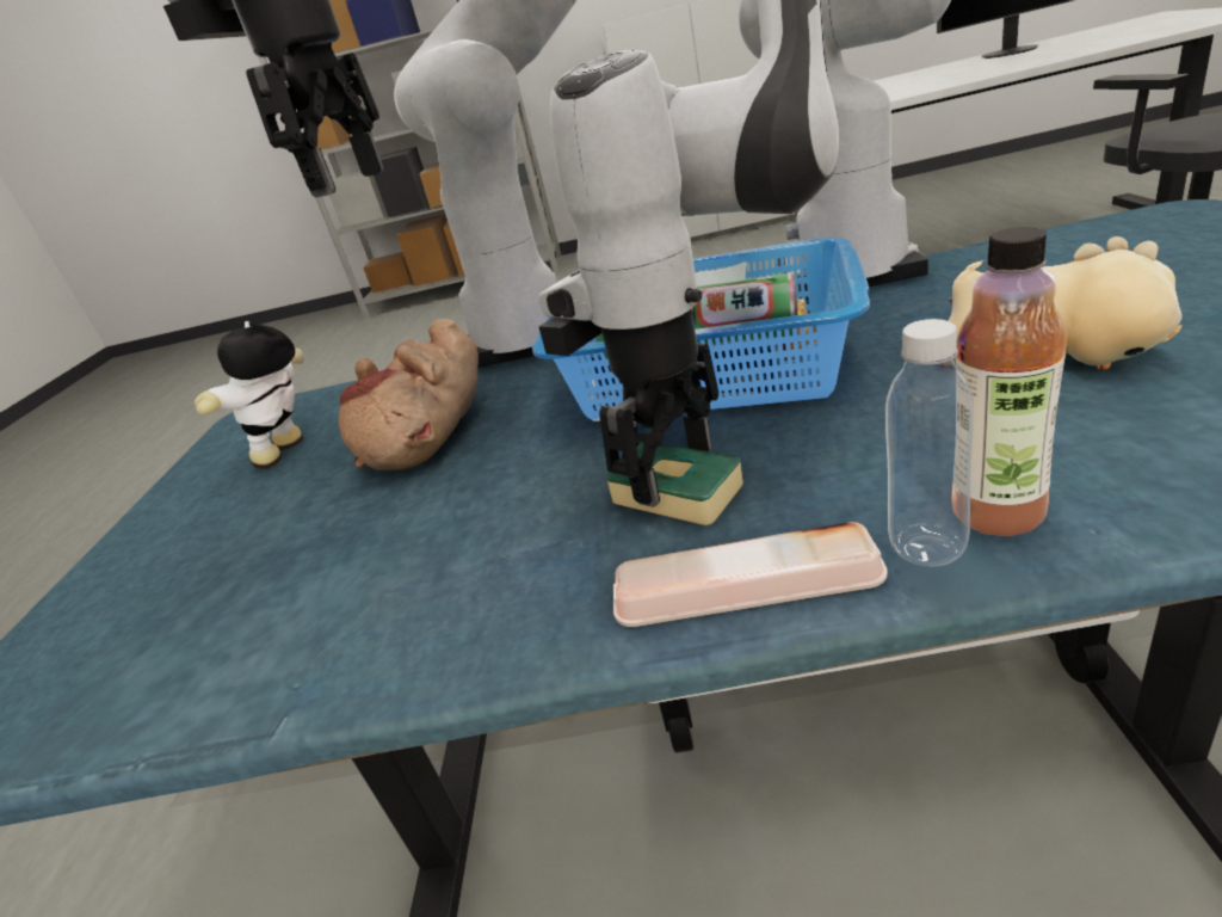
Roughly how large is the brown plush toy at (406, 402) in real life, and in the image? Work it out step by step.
True size ≈ 18.3 cm
Endpoints: (341, 436), (477, 366)
Size in pixels = √((477 − 341)² + (436 − 366)²) = 153 px
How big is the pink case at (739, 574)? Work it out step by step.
True size ≈ 19.2 cm
Endpoints: (613, 595), (880, 551)
Size in pixels = √((880 − 613)² + (595 − 551)²) = 271 px
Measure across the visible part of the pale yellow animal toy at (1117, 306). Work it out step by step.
True size ≈ 10.4 cm
Endpoints: (1102, 248), (1131, 356)
Size in pixels = √((1131 − 1102)² + (356 − 248)²) = 112 px
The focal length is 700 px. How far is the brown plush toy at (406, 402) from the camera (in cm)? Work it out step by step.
Distance from the camera = focal length × true size ÷ size in pixels = 700 × 18.3 ÷ 153 = 83.7 cm
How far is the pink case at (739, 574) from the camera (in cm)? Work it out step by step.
Distance from the camera = focal length × true size ÷ size in pixels = 700 × 19.2 ÷ 271 = 49.6 cm
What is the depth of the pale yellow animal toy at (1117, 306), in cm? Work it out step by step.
Distance from the camera = focal length × true size ÷ size in pixels = 700 × 10.4 ÷ 112 = 65.0 cm
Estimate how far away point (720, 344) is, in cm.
70.9
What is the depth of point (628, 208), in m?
0.484
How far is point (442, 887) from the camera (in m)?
1.118
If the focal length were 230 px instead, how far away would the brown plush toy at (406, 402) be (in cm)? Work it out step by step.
Distance from the camera = focal length × true size ÷ size in pixels = 230 × 18.3 ÷ 153 = 27.5 cm
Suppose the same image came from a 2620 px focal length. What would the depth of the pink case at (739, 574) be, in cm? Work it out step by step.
Distance from the camera = focal length × true size ÷ size in pixels = 2620 × 19.2 ÷ 271 = 185.6 cm
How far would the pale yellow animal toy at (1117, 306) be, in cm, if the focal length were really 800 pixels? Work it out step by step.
Distance from the camera = focal length × true size ÷ size in pixels = 800 × 10.4 ÷ 112 = 74.3 cm
